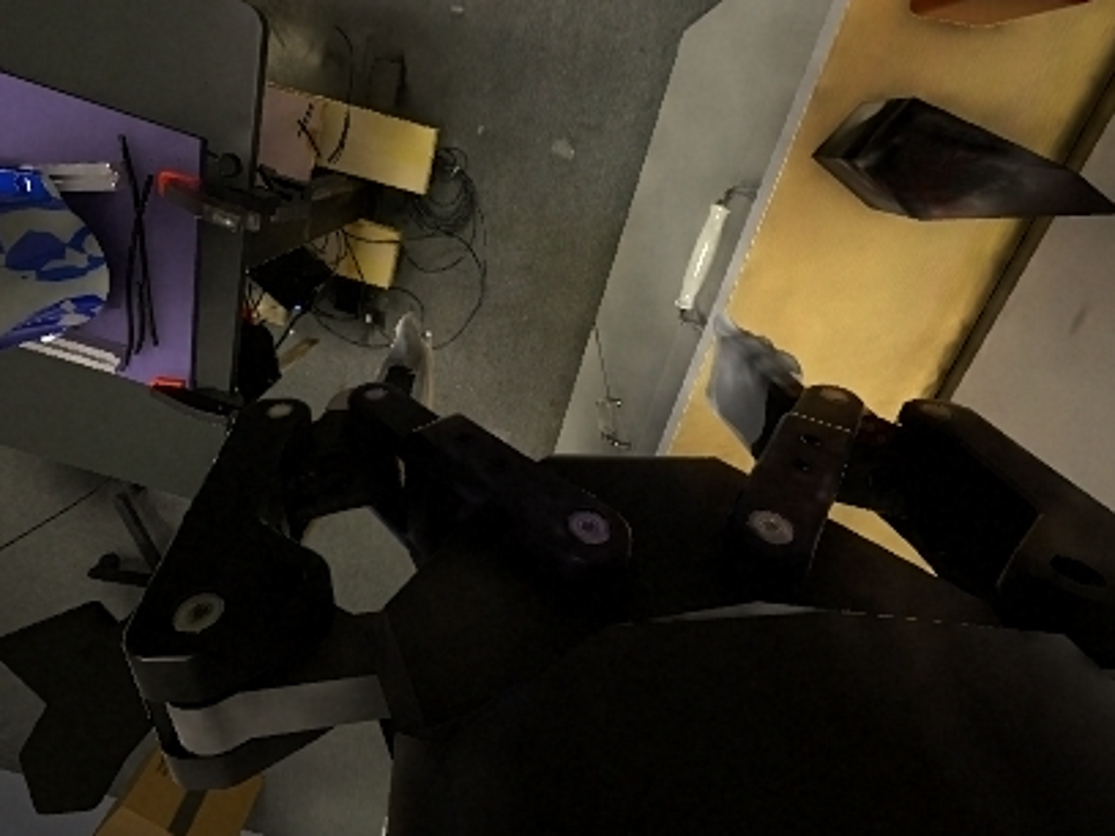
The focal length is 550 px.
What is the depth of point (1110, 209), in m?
0.276
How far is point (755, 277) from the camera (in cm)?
43.2
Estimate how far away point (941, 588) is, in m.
0.075
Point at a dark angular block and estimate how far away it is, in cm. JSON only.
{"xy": [886, 151], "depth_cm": 32.7}
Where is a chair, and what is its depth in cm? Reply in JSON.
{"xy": [88, 692], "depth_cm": 126.3}
